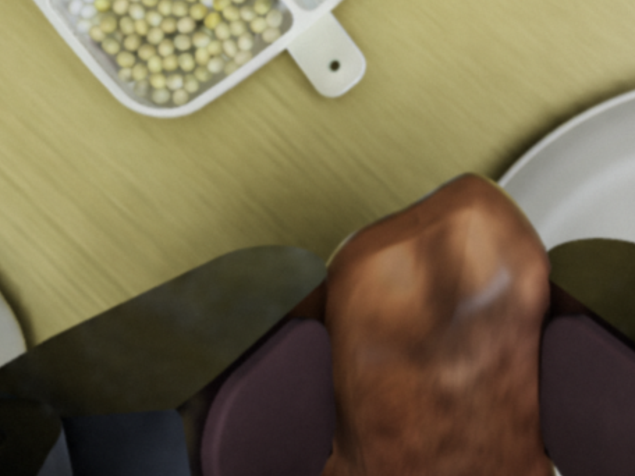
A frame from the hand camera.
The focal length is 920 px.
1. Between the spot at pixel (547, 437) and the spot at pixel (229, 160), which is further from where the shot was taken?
spot at pixel (229, 160)
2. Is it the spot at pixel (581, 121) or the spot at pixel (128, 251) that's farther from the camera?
spot at pixel (128, 251)
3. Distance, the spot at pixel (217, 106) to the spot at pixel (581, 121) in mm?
154
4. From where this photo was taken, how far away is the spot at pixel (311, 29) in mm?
354
